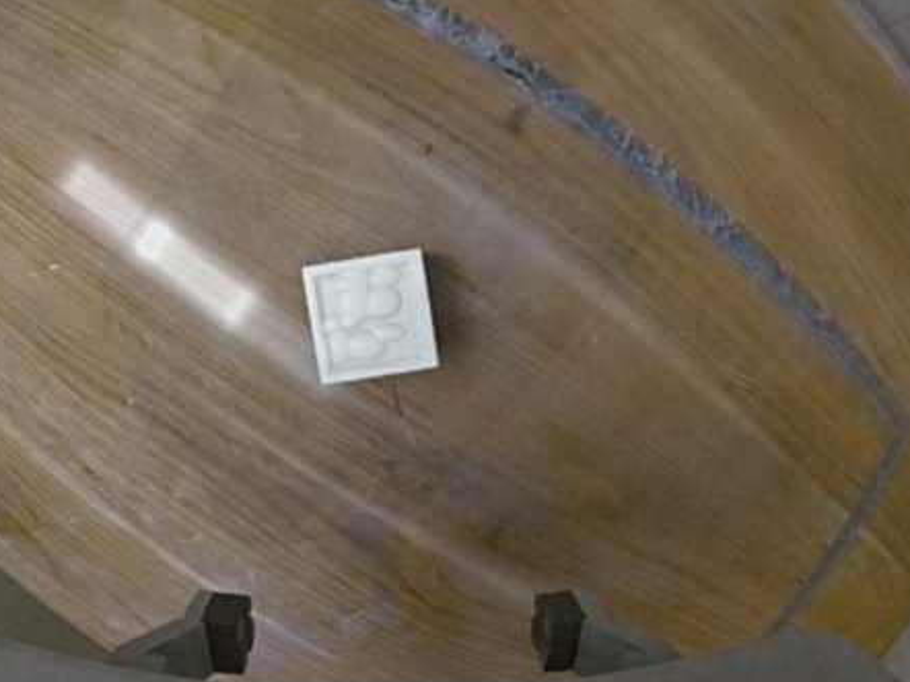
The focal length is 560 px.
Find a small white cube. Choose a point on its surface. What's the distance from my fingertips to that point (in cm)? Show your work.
Where the fingertips would meet: pixel (393, 616), depth ~ 14.0 cm
Small white cube: pixel (388, 334), depth ~ 24.9 cm
Forward = object depth - fingertip depth = 24.9 - 14.0 = 10.9 cm
Right of the fingertips ~ -0.1 cm
Down from the fingertips ~ -7.4 cm
Total distance = sqrt(forward**2 + right**2 + down**2) = sqrt(10.9**2 + (-0.1)**2 + (-7.4)**2) = 13.2 cm
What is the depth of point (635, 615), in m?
0.324
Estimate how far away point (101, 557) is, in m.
0.315
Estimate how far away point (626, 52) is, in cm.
29.3
